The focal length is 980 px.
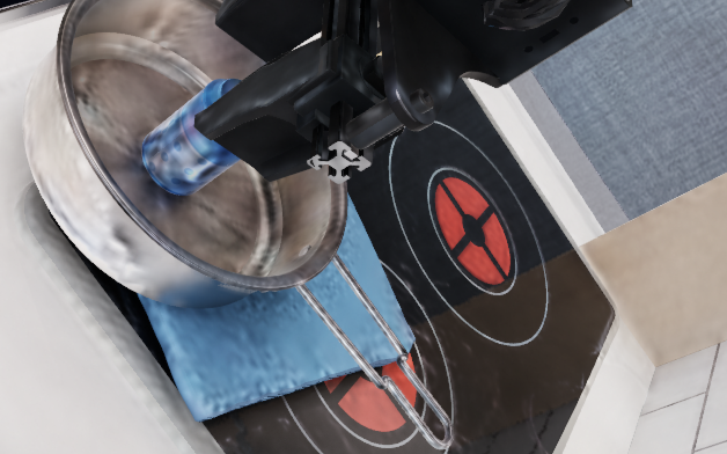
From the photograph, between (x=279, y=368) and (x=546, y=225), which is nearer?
(x=279, y=368)

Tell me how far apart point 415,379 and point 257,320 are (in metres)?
0.05

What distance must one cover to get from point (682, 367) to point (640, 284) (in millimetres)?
47

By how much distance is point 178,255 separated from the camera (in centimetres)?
23.5

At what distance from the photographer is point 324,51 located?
220 mm

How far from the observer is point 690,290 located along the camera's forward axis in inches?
19.10

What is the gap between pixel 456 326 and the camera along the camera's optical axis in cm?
38.0

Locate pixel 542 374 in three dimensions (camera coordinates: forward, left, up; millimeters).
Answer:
(413, -76, -63)

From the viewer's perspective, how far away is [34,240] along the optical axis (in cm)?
25.2

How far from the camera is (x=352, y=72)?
21.8cm

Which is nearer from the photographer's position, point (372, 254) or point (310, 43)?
point (310, 43)

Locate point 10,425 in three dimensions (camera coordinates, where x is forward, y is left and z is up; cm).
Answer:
(22.8, 8.2, -4.6)

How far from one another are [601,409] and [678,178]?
20.3 cm

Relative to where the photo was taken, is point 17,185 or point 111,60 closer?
point 17,185

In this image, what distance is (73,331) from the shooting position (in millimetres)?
252

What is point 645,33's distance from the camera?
1.868 ft

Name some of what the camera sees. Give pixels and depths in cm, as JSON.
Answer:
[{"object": "silver metal pot", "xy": [101, 51], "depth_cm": 28.8}]

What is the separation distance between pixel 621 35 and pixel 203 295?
394mm
